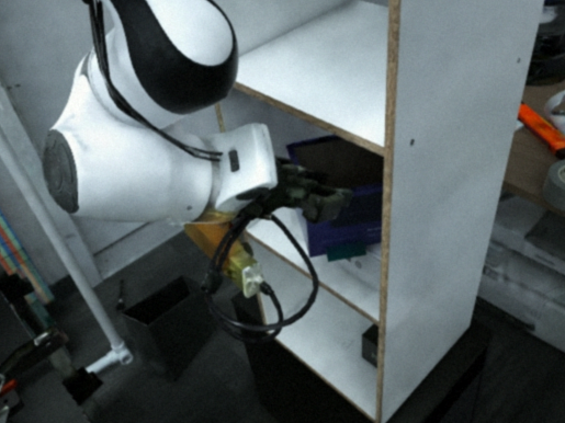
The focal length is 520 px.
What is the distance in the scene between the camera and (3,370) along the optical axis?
1.921 feet

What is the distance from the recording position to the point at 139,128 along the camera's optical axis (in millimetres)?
479

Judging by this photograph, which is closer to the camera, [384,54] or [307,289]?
[384,54]

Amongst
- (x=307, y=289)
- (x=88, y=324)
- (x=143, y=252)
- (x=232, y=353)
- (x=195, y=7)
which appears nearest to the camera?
(x=195, y=7)

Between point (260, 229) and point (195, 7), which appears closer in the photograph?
point (195, 7)

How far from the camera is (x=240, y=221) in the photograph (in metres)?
0.515

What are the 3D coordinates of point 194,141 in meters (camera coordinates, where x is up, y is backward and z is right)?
(0.067, -0.503, -0.084)

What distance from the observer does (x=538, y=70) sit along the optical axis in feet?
4.319

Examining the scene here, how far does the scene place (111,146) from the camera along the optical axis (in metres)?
0.437

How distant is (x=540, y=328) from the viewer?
153.3cm

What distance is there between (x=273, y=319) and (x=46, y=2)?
3.731 ft

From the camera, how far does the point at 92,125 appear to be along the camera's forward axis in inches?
17.60

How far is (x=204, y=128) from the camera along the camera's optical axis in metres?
2.108

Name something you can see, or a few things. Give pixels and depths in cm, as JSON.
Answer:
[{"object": "filament spool", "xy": [551, 71], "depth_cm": 132.6}, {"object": "black open-top container", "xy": [188, 326], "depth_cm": 156.2}]

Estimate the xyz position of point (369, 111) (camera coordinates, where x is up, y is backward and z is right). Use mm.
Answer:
(113, -584, 97)

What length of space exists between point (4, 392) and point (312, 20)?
639 millimetres

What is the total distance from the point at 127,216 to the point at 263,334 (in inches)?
29.52

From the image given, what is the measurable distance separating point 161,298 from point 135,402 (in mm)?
323
